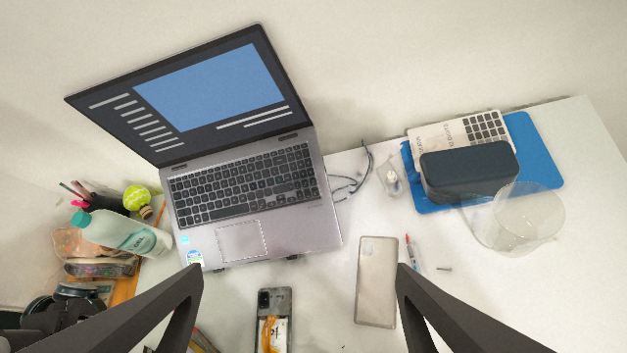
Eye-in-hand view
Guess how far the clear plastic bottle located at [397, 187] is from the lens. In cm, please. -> 58.6 centimeters
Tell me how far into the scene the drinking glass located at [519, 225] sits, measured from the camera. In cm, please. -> 52.4 centimeters
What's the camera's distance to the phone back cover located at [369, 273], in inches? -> 22.7 inches
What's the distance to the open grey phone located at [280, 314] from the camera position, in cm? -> 59.4 centimeters
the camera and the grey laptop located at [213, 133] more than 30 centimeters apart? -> yes
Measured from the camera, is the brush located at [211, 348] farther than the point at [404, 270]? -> yes
